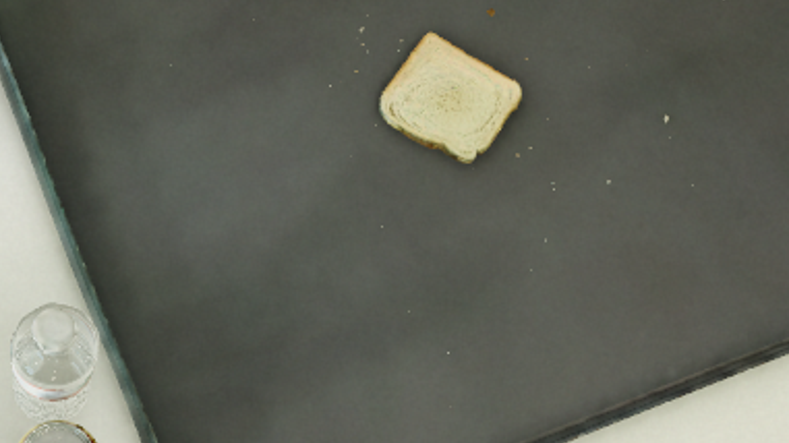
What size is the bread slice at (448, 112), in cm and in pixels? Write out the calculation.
Physical size ≈ 9.8 cm
Endpoints: (399, 86), (494, 137)
Size in the image = √((494 − 399)² + (137 − 86)²) = 108 px
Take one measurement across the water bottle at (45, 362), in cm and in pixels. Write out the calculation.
Physical size ≈ 6.0 cm
Endpoints: (12, 362), (95, 362)
Size in the image = 95 − 12 = 83 px
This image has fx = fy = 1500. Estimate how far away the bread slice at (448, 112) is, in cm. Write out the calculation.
Depth = focal length × physical size / size in the image = 1500 × 9.8 / 108 = 136.1 cm
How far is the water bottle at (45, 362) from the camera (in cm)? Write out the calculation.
Depth = focal length × physical size / size in the image = 1500 × 6.0 / 83 = 108.4 cm
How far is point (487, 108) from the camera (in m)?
1.37
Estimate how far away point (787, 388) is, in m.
1.34
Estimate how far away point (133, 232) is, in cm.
129.7
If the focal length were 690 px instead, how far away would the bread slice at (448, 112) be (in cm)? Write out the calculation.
Depth = focal length × physical size / size in the image = 690 × 9.8 / 108 = 62.6 cm
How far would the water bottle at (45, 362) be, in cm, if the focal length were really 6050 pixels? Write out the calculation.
Depth = focal length × physical size / size in the image = 6050 × 6.0 / 83 = 437.3 cm
